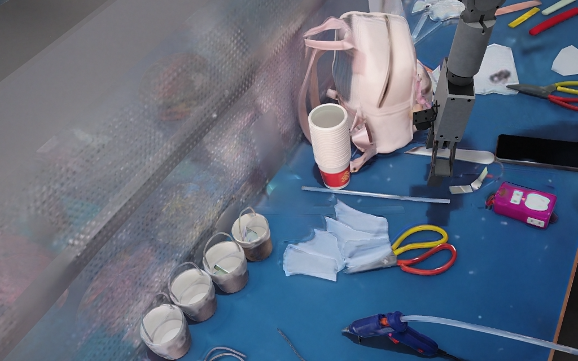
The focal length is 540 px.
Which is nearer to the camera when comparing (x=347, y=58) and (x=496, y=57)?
(x=347, y=58)

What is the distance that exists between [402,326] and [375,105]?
1.480 ft

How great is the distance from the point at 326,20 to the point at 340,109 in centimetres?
20.5

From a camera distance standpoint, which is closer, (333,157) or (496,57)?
(333,157)

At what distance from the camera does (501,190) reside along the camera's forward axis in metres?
0.98

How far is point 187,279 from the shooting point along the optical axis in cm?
94.6

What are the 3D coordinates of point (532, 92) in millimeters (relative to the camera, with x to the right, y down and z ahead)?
(538, -194, 1187)

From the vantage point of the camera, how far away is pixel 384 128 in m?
1.09

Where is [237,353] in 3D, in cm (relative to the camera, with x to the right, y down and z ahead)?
(-8.4, 28.5, 88.4)

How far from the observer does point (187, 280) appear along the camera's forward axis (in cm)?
94.7

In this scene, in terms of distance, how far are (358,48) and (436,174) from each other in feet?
1.01

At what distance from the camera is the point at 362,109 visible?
1.08 meters

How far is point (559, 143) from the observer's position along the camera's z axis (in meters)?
1.07

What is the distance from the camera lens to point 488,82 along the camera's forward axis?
1.24m

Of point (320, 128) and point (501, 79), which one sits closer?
point (320, 128)

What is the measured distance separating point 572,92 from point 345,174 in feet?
1.78

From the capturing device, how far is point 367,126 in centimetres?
106.9

